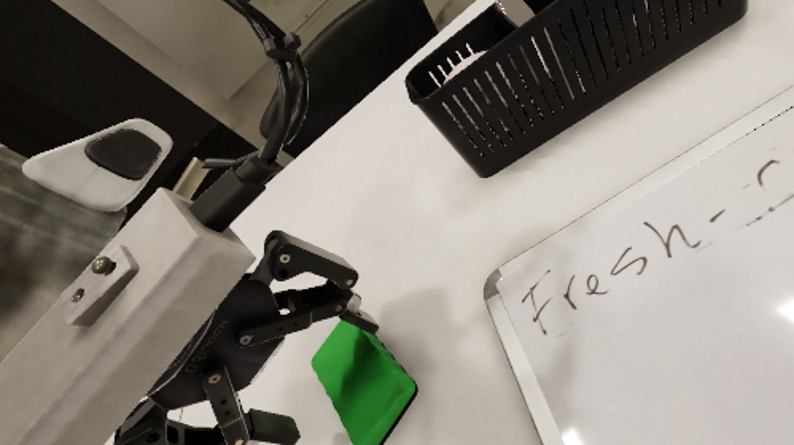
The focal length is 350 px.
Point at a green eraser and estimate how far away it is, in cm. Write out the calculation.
Location: (369, 383)
Edges: (334, 406), (392, 357)
Apparent span = √((392 − 334)² + (406 − 357)²) = 76 px
Actual span ≈ 5.7 cm
Depth = focal length × actual span ÷ apparent span = 350 × 5.7 ÷ 76 = 26.2 cm
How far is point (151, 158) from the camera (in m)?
0.185
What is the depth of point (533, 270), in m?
0.250
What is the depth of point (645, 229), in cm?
22.2
